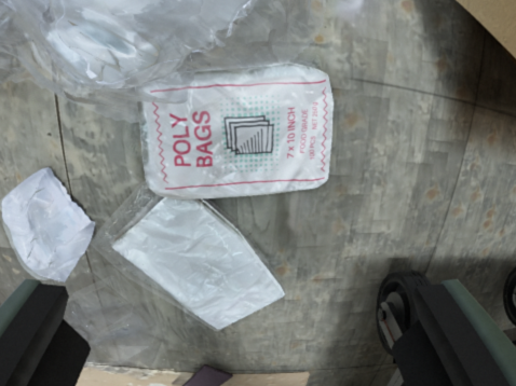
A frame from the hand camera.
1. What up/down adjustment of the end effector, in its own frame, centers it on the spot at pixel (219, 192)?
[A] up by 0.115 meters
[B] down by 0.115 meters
B
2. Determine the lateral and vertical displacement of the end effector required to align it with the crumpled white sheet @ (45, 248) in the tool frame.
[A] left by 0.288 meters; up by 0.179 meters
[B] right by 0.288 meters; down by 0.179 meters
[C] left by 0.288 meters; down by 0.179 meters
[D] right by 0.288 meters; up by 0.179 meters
C
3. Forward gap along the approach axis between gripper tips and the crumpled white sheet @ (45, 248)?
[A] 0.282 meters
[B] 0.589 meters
A
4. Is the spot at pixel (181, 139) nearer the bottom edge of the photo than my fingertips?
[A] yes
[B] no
B
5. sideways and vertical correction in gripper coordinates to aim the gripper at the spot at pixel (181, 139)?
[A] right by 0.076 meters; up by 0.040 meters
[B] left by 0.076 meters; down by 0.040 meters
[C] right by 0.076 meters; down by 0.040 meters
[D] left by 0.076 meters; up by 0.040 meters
B
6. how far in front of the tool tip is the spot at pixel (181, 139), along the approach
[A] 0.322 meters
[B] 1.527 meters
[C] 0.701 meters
A
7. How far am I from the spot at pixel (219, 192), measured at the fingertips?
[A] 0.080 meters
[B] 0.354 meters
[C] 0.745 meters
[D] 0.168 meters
B
